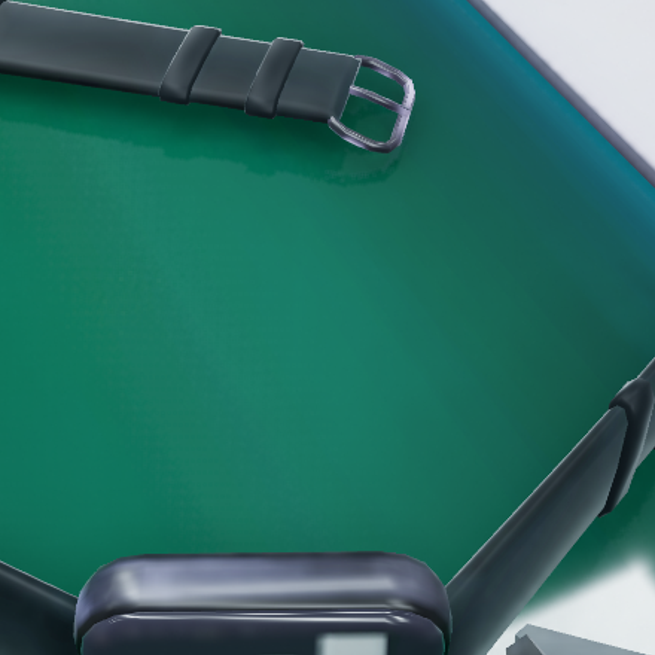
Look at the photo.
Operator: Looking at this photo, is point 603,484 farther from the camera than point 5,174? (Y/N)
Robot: N
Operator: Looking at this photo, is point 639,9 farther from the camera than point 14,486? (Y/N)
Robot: Y
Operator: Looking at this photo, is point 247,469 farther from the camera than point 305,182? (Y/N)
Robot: N
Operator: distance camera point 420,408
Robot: 7.6 inches
